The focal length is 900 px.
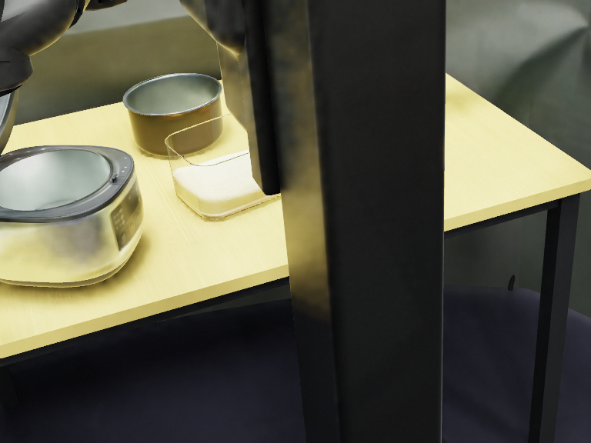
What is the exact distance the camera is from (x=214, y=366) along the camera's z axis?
238.6 cm

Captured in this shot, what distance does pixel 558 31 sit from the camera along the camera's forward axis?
6.997 feet

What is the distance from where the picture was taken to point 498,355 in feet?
7.66

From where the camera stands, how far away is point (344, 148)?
0.94 metres

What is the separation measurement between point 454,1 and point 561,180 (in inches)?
28.30

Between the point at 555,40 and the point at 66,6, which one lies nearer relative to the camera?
the point at 66,6

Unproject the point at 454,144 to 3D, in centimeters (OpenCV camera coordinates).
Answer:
(31.5, -15.2, 177.9)

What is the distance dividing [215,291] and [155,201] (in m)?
0.31

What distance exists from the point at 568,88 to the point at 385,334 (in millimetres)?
1286

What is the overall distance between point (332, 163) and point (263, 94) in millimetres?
171

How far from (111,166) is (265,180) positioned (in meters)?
0.43

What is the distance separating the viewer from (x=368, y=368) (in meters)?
1.11

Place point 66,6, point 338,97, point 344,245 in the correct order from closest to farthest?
point 66,6 → point 338,97 → point 344,245

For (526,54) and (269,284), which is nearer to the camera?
(269,284)

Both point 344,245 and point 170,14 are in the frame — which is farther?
point 170,14

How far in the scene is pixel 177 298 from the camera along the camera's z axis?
1427 millimetres

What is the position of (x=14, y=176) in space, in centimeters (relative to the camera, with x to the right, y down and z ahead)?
(-47.7, -7.6, 152.0)

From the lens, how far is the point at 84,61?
79.26 inches

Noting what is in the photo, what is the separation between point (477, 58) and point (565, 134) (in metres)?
0.29

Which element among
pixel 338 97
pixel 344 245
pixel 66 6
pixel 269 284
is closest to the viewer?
pixel 66 6

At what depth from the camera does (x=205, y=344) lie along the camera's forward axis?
246.7cm

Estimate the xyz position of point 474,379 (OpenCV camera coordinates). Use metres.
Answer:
(0.452, 0.400, 2.266)

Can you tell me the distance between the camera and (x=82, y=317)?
1.39m
